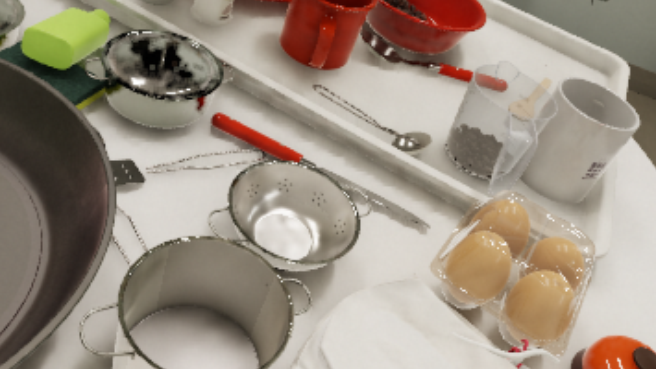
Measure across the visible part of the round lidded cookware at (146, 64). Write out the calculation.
Actual size: about 9.6 cm
Edges: (105, 64), (218, 64)
Size in pixels = 218 - 105 = 113 px
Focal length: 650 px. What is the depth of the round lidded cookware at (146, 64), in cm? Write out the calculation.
Distance = focal length * actual size / size in pixels = 650 * 9.6 / 113 = 55.2 cm
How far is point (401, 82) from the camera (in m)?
0.72
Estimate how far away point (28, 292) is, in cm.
39.4
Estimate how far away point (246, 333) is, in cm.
42.2
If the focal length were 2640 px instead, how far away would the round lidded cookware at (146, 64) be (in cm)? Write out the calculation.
Distance = focal length * actual size / size in pixels = 2640 * 9.6 / 113 = 224.3 cm
